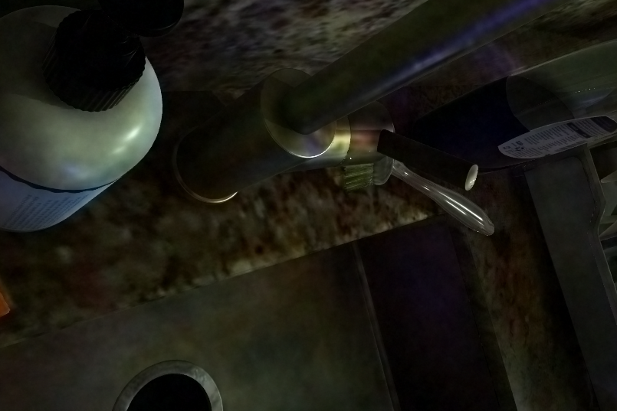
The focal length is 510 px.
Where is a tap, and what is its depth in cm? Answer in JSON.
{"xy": [198, 156], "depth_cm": 29.2}
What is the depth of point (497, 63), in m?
0.49
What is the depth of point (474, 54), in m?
0.44
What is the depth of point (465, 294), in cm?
50.4
